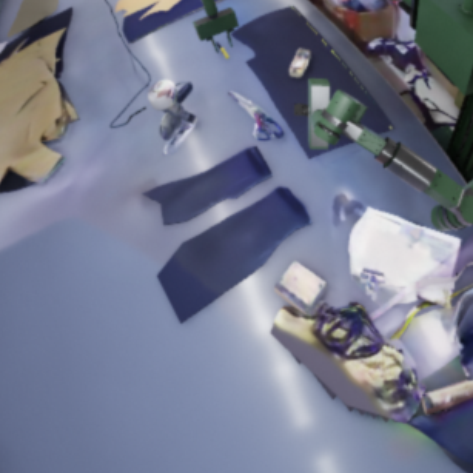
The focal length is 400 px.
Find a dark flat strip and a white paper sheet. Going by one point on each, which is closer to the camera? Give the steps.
Dark flat strip: at (171, 194), depth ≈ 122.9 cm
White paper sheet: at (387, 273), depth ≈ 99.2 cm
Depths: 99.2 < 122.9
Answer: white paper sheet
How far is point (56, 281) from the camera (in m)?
1.227
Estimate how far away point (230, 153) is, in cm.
124.2
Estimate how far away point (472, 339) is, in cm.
86.4
